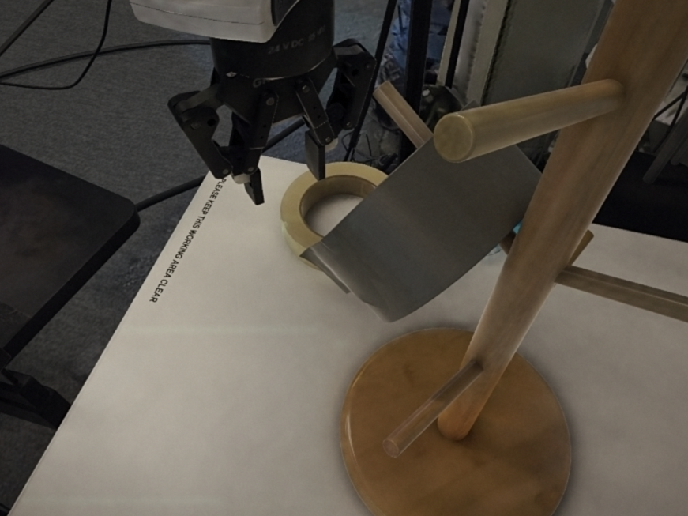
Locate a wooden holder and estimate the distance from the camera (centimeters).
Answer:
[426,438], 39.2 centimeters

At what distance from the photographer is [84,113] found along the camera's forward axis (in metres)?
1.73

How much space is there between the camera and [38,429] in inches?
44.96

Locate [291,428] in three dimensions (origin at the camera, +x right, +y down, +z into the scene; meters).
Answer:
(-0.039, 0.126, 0.408)

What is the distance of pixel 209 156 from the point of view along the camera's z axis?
35.9 centimetres

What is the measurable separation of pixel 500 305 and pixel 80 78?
74.9 cm

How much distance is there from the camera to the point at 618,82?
0.15m

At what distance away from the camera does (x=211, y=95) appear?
0.34 meters

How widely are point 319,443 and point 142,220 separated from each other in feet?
3.98

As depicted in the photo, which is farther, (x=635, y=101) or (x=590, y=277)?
(x=590, y=277)

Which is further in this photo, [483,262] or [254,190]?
[483,262]

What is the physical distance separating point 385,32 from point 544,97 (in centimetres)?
71.9

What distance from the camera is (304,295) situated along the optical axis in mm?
477

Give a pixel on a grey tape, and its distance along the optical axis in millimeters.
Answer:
(449, 208), 216 millimeters

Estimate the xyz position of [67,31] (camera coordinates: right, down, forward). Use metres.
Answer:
(-0.994, -0.816, 1.990)

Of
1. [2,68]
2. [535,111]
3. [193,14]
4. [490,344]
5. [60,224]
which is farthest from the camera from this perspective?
[2,68]

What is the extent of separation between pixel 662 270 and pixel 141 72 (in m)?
1.78

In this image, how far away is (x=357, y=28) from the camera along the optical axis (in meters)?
2.02

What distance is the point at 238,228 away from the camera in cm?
51.9
